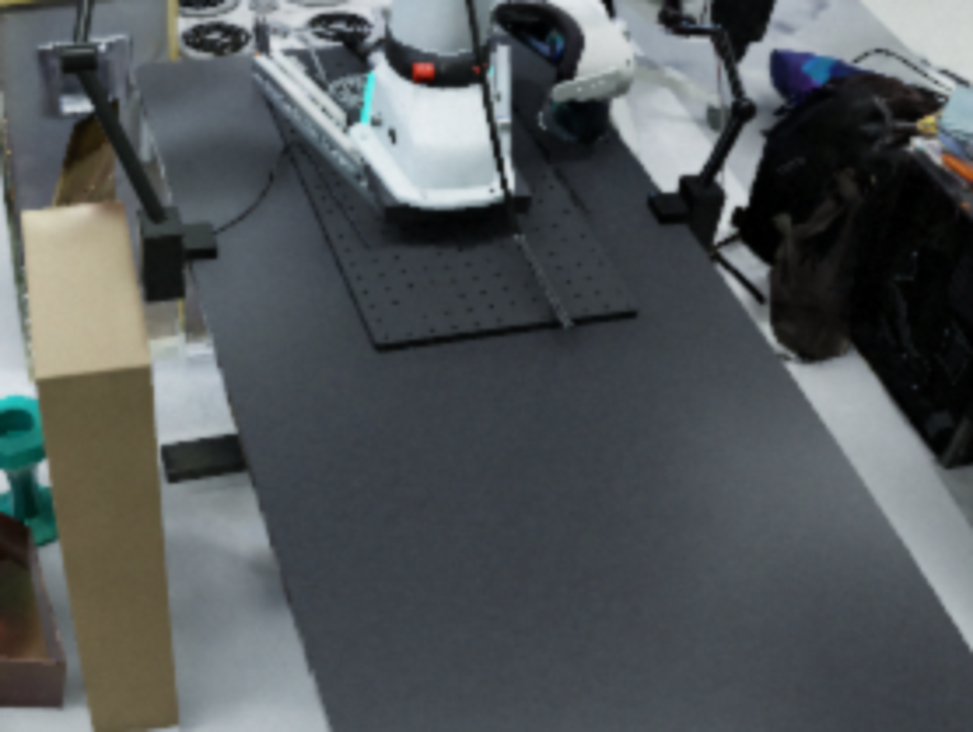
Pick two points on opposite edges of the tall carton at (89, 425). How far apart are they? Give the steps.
True size ≈ 12.0 cm
Endpoints: (42, 431), (153, 419)
Size in pixels = √((153 - 42)² + (431 - 419)²) = 112 px
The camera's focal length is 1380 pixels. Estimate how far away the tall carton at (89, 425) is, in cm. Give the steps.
Distance from the camera = focal length · true size / size in pixels = 1380 · 12.0 / 112 = 147.9 cm
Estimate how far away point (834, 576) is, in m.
1.272
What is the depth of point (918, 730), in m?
1.162
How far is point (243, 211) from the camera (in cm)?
155.4
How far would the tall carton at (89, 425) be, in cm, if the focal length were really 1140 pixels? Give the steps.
Distance from the camera = focal length · true size / size in pixels = 1140 · 12.0 / 112 = 122.1 cm
